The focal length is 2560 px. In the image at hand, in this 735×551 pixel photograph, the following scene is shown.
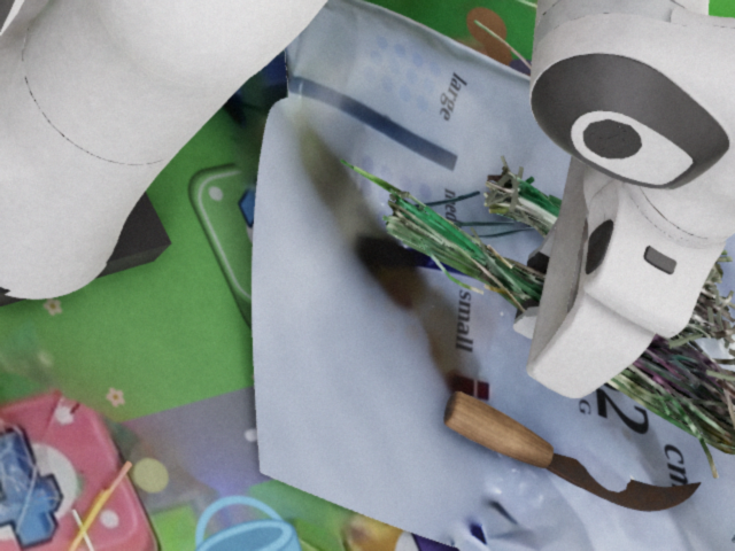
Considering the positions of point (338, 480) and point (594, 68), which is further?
point (338, 480)

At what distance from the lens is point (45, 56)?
4.575ft

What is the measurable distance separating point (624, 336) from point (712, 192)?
0.103m

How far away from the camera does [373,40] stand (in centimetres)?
168.4

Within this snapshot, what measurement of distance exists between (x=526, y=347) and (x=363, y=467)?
164mm

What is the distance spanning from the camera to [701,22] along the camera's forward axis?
1387mm

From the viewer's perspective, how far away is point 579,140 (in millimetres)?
1398

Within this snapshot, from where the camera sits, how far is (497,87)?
1782 millimetres

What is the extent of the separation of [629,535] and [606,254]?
0.294m

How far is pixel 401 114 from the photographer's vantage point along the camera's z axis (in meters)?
1.704

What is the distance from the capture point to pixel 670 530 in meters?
1.707

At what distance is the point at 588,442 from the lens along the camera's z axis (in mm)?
1702

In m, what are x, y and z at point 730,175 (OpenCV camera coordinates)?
(0.201, -0.056, 1.421)

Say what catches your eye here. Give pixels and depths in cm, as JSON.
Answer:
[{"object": "curved knife", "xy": [641, 495], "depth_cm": 170.5}]

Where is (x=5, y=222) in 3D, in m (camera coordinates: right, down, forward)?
(-0.208, -0.031, 1.470)

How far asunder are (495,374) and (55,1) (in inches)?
17.74

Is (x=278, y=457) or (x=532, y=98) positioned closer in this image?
(x=532, y=98)

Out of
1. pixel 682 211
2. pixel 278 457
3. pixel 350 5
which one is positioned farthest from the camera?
pixel 350 5
